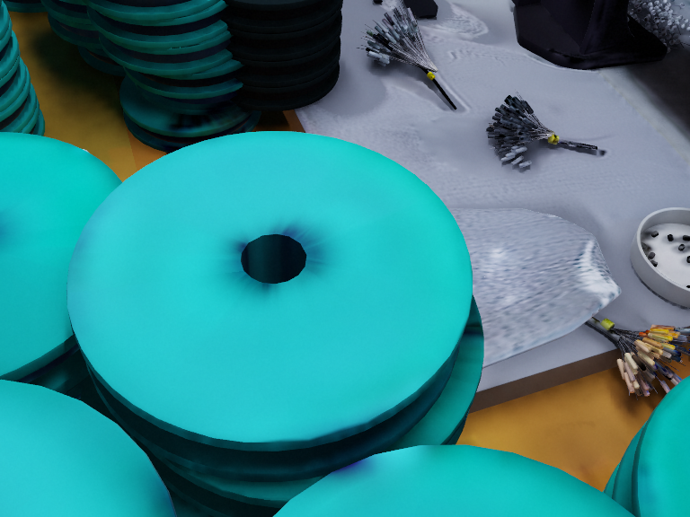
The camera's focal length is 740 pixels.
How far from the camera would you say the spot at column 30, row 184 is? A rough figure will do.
I'd say 18 cm.

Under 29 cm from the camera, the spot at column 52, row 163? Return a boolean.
true

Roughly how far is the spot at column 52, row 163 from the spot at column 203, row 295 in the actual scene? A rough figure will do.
roughly 7 cm

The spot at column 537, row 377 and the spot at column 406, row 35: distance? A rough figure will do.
Around 22 cm, point to point.

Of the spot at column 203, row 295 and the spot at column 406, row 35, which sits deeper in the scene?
The spot at column 406, row 35 is more distant.

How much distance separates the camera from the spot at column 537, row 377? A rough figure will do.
Its depth is about 31 cm.

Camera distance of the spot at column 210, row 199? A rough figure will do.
16 cm from the camera.

